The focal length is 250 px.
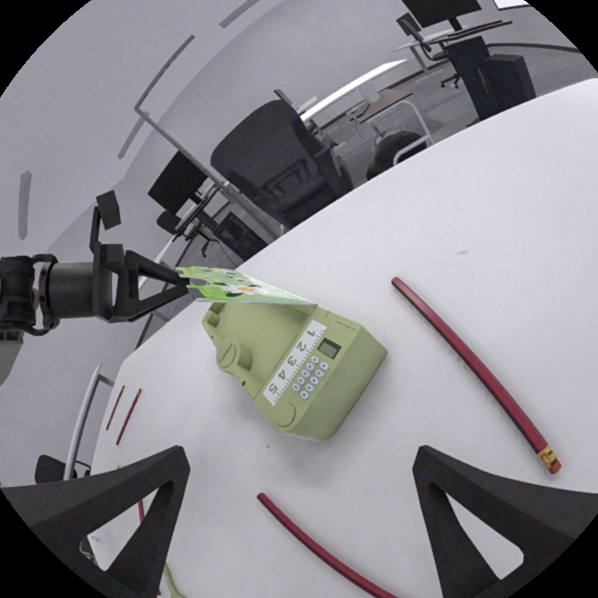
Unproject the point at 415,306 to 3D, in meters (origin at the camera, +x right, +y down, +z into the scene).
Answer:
(0.089, 0.006, 0.179)

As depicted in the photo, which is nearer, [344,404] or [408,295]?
[344,404]

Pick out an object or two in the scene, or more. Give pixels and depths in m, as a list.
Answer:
- green pencil case (297, 351): 0.180 m
- red pencil (478, 369): 0.120 m

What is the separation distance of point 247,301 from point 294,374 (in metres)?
0.059

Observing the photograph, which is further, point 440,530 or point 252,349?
point 252,349

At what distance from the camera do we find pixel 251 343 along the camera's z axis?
0.843 ft

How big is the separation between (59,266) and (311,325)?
9.82 inches

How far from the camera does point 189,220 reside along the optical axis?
1670 millimetres

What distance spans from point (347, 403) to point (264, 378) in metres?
0.080

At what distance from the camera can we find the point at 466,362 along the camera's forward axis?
0.130 metres

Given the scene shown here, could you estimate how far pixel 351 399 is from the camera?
16.7 cm

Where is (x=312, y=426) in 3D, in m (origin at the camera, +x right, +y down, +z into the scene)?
(0.009, 0.085, 0.152)

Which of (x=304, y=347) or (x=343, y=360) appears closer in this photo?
(x=343, y=360)

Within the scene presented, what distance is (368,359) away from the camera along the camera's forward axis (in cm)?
16.6

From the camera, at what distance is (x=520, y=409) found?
90 mm

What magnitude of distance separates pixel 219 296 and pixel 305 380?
78 mm

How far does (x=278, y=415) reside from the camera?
0.155 m

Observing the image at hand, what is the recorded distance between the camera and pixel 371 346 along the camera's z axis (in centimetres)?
16.5
